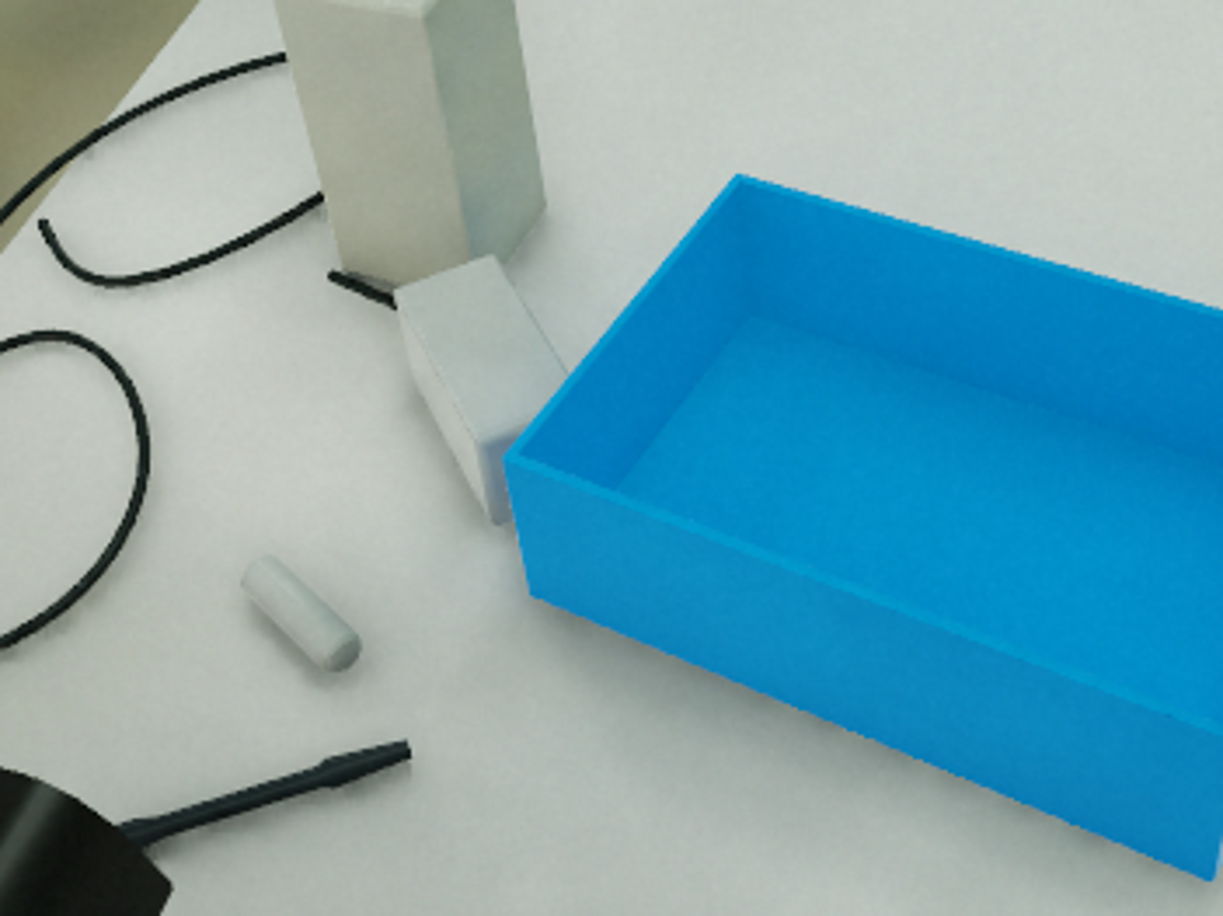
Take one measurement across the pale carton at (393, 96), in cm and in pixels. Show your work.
Actual size ≈ 8.6 cm
Opposite edges: (299, 111), (526, 75)
Size in pixels = √((526 − 299)² + (111 − 75)²) = 230 px
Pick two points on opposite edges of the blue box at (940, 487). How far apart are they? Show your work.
Actual size ≈ 16.5 cm
Opposite edges: (839, 727), (1038, 257)
Size in pixels = √((1038 − 839)² + (727 − 257)²) = 510 px
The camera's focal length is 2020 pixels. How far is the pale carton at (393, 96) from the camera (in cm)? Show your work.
Distance = focal length × actual size ÷ size in pixels = 2020 × 8.6 ÷ 230 = 75.5 cm
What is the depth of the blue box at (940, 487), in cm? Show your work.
Distance = focal length × actual size ÷ size in pixels = 2020 × 16.5 ÷ 510 = 65.4 cm
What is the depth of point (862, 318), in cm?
70.4
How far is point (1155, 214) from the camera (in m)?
0.746
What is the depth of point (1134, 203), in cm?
75.2
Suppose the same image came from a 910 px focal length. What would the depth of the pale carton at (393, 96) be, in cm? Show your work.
Distance = focal length × actual size ÷ size in pixels = 910 × 8.6 ÷ 230 = 34.0 cm
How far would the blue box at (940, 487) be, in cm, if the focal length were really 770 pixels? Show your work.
Distance = focal length × actual size ÷ size in pixels = 770 × 16.5 ÷ 510 = 24.9 cm
